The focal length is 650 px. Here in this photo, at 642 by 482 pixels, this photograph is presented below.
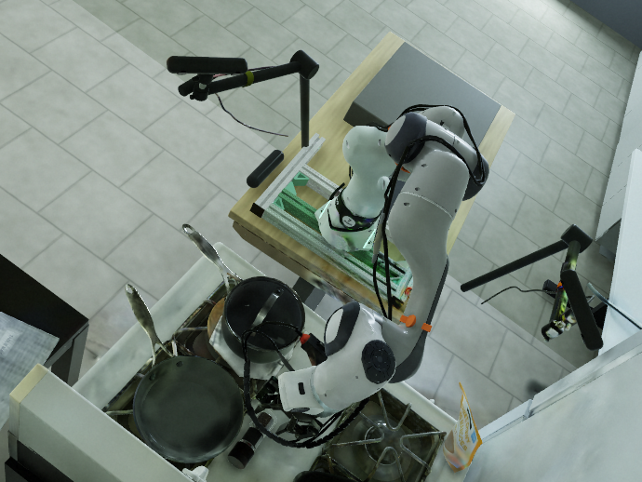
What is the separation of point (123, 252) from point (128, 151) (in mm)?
514

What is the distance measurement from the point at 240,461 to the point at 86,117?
78.71 inches

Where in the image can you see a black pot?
(212, 252)

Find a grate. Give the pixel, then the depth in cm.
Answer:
(429,471), 136.6 cm

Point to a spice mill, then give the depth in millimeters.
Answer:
(248,445), 1248 millimeters

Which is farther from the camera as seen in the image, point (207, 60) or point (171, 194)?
point (171, 194)

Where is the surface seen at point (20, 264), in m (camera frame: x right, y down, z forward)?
(-1.066, 0.084, 2.293)

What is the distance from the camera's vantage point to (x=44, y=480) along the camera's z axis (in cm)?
113.7

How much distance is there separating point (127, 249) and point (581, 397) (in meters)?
1.774

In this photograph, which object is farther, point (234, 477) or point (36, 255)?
point (36, 255)

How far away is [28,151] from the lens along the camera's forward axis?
2569 millimetres

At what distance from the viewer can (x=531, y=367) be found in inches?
113.39

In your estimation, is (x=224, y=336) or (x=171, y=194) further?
(x=171, y=194)

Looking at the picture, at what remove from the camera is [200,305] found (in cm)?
142.1

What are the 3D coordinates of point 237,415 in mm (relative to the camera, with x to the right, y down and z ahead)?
(-160, 335, 1244)

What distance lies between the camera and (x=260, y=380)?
4.544ft

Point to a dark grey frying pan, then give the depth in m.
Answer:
[196, 412], 1.245 m

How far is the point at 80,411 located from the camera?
94.9cm

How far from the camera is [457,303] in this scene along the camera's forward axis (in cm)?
293.2

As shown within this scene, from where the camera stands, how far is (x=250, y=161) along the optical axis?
296.7 cm

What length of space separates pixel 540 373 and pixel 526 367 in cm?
7.2
